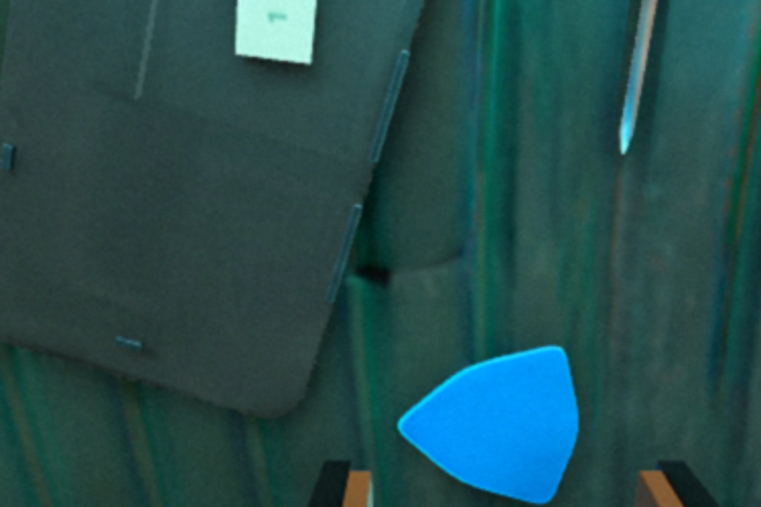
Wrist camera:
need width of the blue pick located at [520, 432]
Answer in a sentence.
It's about 2.8 cm across.

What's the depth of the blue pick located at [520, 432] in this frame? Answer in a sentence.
It's roughly 11.7 cm from the lens.

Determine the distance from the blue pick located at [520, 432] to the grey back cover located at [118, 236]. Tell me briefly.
Around 7.5 cm, point to point.

